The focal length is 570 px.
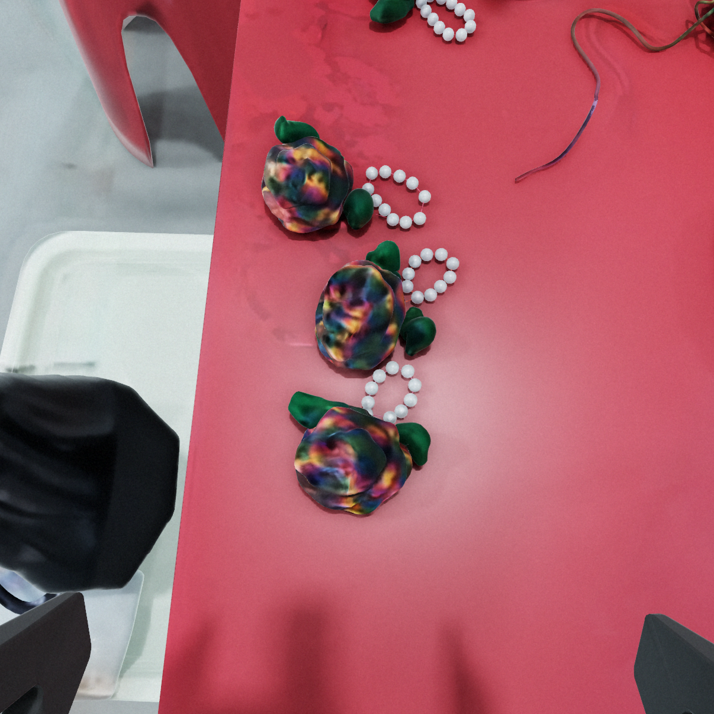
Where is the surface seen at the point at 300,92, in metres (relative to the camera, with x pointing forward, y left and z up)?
(0.338, 0.033, 0.157)

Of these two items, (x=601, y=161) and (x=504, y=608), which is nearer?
(x=504, y=608)

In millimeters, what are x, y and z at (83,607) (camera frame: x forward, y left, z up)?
(101, 49, -45)

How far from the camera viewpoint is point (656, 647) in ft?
0.312

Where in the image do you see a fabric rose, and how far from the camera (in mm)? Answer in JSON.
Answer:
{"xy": [352, 325], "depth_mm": 275}

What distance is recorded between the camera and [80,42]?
0.922 meters

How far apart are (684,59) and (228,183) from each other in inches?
11.07

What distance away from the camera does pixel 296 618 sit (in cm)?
26.5

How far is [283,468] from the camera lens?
0.926 ft

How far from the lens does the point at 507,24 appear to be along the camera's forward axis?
34.8 centimetres

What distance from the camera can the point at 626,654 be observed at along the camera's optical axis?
259mm

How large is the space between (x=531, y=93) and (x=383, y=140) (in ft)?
0.304

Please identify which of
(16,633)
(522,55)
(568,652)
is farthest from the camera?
(522,55)

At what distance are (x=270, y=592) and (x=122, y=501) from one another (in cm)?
28.1

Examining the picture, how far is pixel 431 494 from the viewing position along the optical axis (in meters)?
0.278

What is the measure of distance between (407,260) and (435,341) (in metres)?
0.048

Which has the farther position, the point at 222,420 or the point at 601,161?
the point at 601,161

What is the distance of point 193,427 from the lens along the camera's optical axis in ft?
0.946
